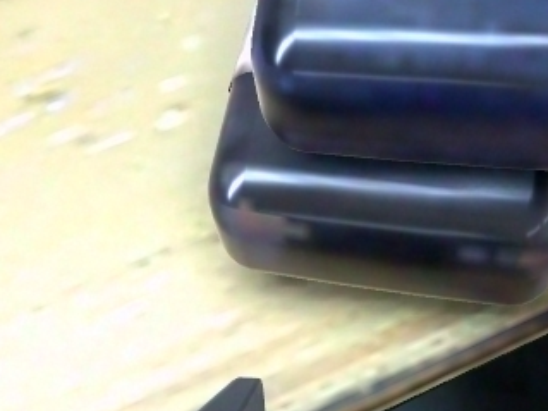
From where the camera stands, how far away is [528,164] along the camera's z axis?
145 mm

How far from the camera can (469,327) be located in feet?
0.555

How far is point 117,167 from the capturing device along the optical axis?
0.194m

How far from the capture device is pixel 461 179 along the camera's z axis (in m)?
0.154

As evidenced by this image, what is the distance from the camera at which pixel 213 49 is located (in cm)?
20.6

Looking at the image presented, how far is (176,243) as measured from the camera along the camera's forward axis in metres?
0.184

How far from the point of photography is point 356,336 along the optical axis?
17.1 cm

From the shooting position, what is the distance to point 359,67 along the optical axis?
13.8 centimetres

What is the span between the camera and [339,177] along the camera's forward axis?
157mm
